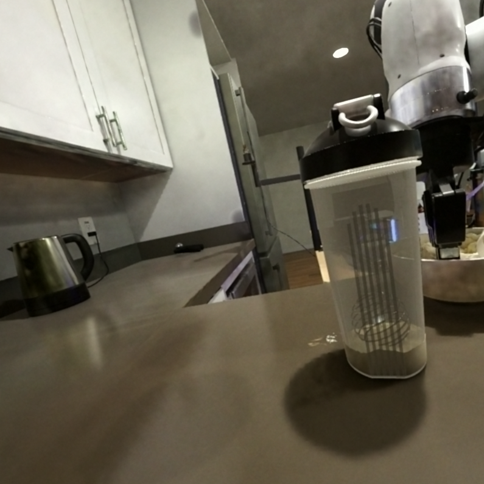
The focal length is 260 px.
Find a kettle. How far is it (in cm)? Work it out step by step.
Location: (31, 256)
Edges: (46, 236), (59, 290)
Size in the image = sqrt((59 - 46)^2 + (290 - 236)^2) = 56 px
Physical size: about 14.6 cm
Distance = focal length * physical size / size in the image = 260 * 14.6 / 56 = 67.8 cm
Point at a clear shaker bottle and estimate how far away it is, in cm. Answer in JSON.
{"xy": [371, 220], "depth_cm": 18.7}
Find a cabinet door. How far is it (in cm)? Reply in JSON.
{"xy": [106, 56], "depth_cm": 96.5}
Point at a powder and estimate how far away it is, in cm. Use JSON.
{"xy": [362, 360], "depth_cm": 22.2}
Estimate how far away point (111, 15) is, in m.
1.046
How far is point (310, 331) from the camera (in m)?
0.320
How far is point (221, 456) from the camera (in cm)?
17.9
